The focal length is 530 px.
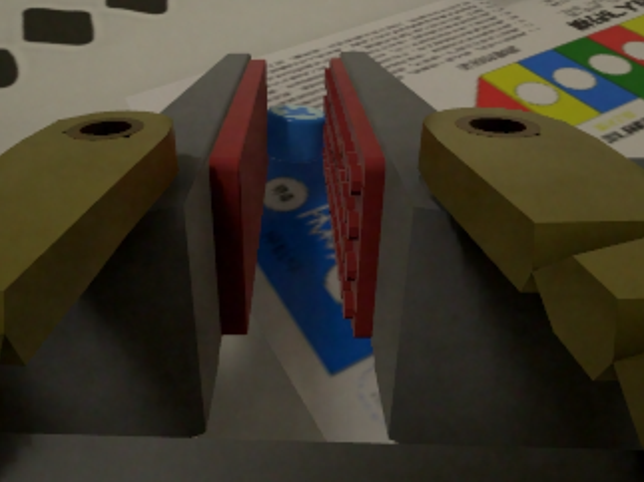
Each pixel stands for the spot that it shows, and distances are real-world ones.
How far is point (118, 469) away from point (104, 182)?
0.017 m

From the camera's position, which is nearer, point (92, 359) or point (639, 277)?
point (639, 277)

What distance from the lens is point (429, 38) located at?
0.520 ft

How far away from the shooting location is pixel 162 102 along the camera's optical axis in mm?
134

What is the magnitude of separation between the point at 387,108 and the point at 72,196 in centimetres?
4.3

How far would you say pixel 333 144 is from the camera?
76mm

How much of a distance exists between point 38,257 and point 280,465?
0.014 metres

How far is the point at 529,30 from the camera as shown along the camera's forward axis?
162mm

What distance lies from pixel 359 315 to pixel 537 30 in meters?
0.138

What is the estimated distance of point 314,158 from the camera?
0.339ft

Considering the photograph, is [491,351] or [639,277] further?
[491,351]

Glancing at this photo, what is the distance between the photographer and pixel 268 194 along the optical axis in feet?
0.375

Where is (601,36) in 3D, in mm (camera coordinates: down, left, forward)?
(-59, -79, 160)

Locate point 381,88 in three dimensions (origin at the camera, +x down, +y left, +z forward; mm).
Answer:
(-21, -8, 73)

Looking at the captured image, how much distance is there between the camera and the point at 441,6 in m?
0.172

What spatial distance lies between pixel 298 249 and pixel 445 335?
63 millimetres

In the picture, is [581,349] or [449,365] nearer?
[581,349]

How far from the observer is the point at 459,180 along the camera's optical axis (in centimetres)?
3.5

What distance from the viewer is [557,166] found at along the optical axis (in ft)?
0.111

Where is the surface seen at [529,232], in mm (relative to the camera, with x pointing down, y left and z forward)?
(-1, -10, 28)

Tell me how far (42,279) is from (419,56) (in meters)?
0.145
